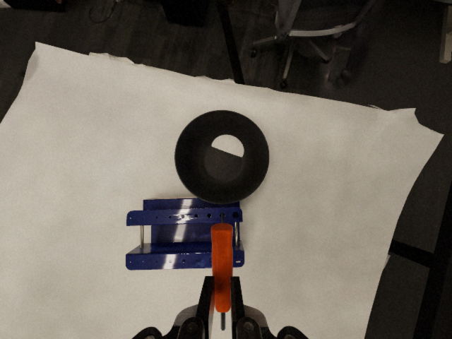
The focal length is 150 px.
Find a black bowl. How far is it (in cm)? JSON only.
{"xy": [231, 172], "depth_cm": 32.1}
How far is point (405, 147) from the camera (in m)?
0.277
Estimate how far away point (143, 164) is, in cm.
32.8
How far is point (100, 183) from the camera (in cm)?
32.5
